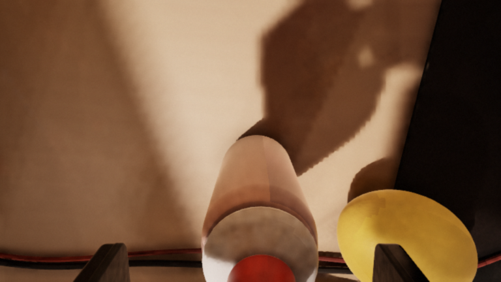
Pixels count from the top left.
- how far is the red cable @ <60, 259> off the gripper line vertically in the hand cam
A: down 6 centimetres
B: up 6 centimetres
- A
- If I want the fingers aimed exactly at the black cable @ <59, 267>, how do I shift them without going forward?
A: left 12 centimetres / up 6 centimetres
B: left 12 centimetres / down 6 centimetres
C: right 12 centimetres / down 6 centimetres
D: right 12 centimetres / up 6 centimetres
- B
- Side offset from my fingertips to the red cable @ <60, 259>?
A: left 12 centimetres
B: right 12 centimetres
- A
- What is the remaining forward travel for the fingers to reach the red cable @ <60, 259>?
A: 37 centimetres
B: 9 centimetres
C: 14 centimetres
D: 23 centimetres
- B
- Please say distance from gripper finger tip until the spot at pixel <498, 109>.
A: 9 centimetres
B: 17 centimetres
C: 32 centimetres
D: 61 centimetres
- B
